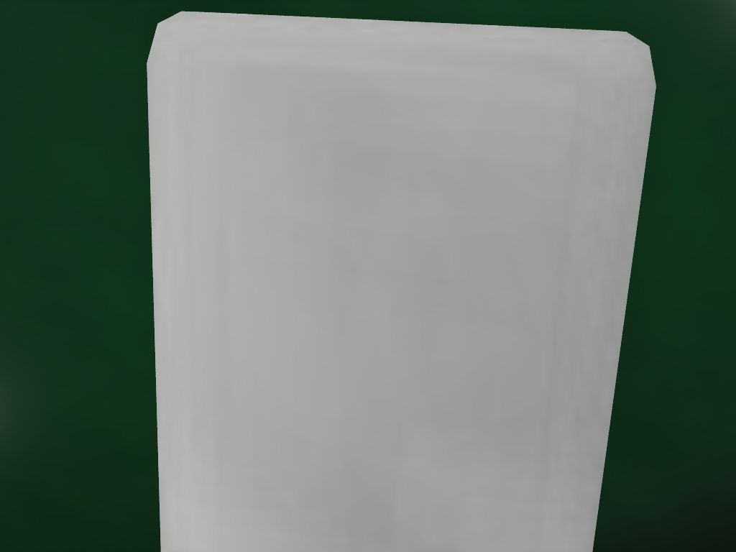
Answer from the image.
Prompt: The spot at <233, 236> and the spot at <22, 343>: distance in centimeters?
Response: 9 centimeters

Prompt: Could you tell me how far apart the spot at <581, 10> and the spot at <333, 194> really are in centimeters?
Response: 7 centimeters

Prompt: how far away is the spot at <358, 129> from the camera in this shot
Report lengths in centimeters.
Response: 6 centimeters

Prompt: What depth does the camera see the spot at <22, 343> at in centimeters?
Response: 14 centimeters

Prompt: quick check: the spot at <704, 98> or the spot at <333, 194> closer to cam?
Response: the spot at <333, 194>

